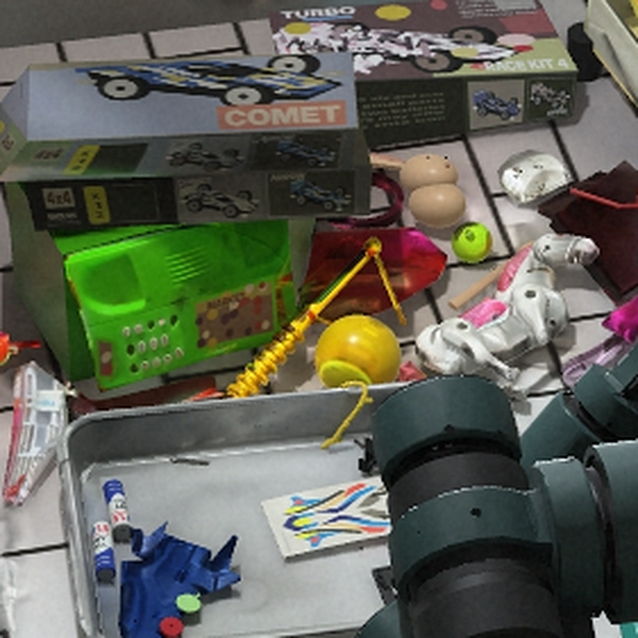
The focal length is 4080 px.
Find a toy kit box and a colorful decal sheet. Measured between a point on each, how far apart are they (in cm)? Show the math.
Toy kit box: pixel (266, 194), depth ≈ 289.5 cm
Colorful decal sheet: pixel (330, 525), depth ≈ 282.1 cm
Offset across the image ≈ 23.6 cm
Depth offset = 289.5 − 282.1 = 7.4 cm
Distance = √(offset across the image² + depth offset²) = √(23.6² + 7.4²) = 24.7 cm
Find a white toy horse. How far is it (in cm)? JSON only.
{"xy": [527, 294], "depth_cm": 295.9}
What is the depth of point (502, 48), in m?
3.203
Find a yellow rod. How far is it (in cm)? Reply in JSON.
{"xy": [259, 364], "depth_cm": 291.7}
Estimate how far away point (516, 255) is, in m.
3.039
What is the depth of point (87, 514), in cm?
283.5
